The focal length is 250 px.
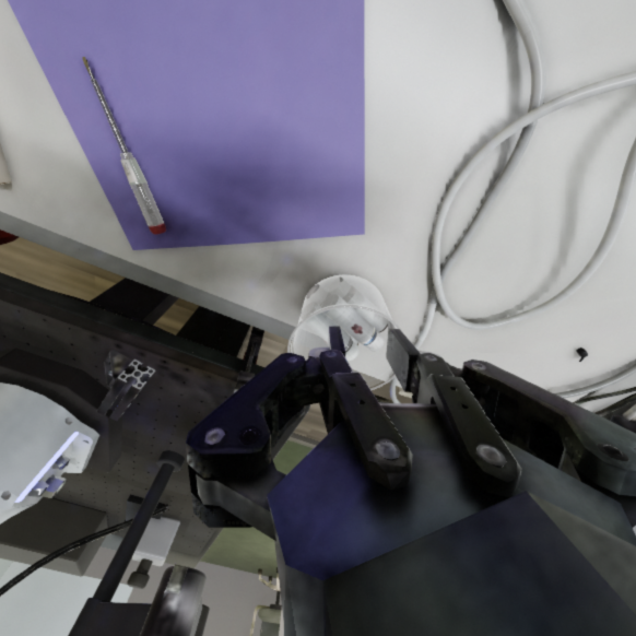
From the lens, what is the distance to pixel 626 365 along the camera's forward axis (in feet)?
1.112

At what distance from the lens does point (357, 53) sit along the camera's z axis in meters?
0.155

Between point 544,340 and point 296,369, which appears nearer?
point 296,369

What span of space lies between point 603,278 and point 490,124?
0.208 meters

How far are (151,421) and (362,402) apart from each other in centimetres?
45.4

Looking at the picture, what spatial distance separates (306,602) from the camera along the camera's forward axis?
43 mm

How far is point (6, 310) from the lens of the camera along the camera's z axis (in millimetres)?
282

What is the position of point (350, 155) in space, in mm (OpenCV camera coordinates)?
(26, -145, 197)

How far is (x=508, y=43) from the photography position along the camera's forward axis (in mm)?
152

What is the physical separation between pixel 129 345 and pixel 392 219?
13.64 inches

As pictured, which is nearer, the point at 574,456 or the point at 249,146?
the point at 574,456

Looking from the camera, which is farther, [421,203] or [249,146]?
[421,203]

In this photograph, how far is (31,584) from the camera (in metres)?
1.027

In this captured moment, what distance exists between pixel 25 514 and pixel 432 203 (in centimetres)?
108.1

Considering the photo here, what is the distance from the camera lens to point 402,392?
1374mm

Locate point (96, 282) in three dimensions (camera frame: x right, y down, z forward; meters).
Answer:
(-1.108, -0.198, 1.146)

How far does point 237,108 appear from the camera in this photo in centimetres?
17.7
